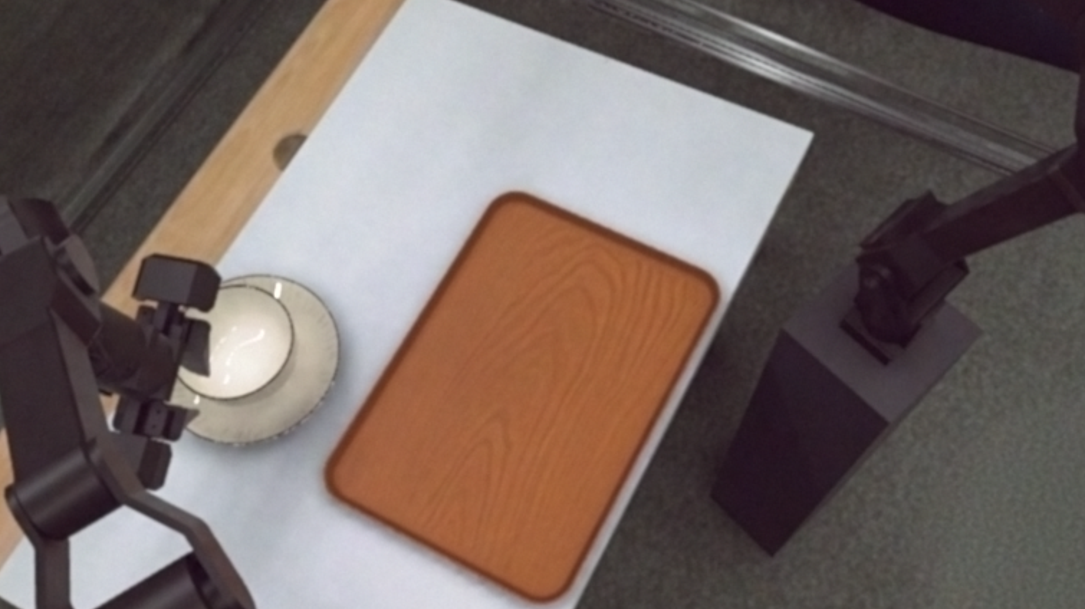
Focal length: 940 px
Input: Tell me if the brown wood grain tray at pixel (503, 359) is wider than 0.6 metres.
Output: no
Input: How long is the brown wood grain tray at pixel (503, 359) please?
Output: I'd say 0.376 metres.
